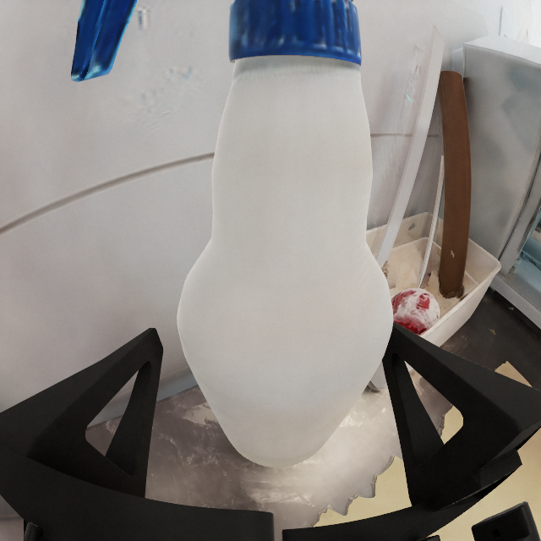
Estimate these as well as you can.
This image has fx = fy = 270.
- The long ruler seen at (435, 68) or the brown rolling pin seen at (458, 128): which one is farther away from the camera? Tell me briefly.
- Farther: the brown rolling pin
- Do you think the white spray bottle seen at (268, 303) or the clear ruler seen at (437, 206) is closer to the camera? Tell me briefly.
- Going with the white spray bottle.
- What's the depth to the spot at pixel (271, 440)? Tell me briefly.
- Maybe 10cm.
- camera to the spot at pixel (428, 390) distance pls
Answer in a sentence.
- The camera is 21cm from the spot at pixel (428, 390).
